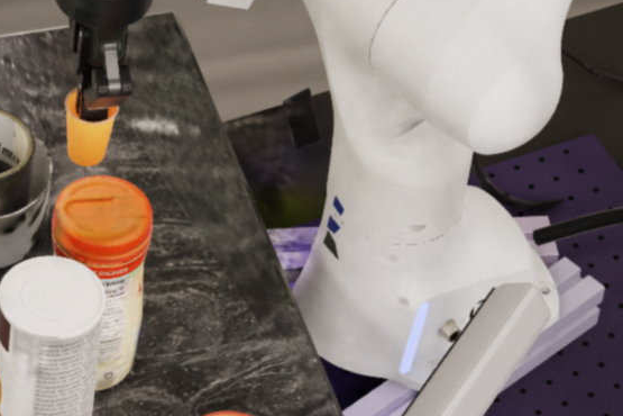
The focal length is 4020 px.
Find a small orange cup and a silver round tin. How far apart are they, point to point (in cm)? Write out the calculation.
Small orange cup: pixel (83, 137), depth ≈ 306.7 cm
Silver round tin: pixel (18, 237), depth ≈ 315.7 cm
Offset across the image ≈ 9.4 cm
Depth offset = 315.7 - 306.7 = 9.0 cm
Straight-line distance = √(offset across the image² + depth offset²) = √(9.4² + 9.0²) = 13.0 cm
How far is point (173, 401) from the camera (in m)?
3.09
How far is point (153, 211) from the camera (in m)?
3.23
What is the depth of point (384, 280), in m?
3.23
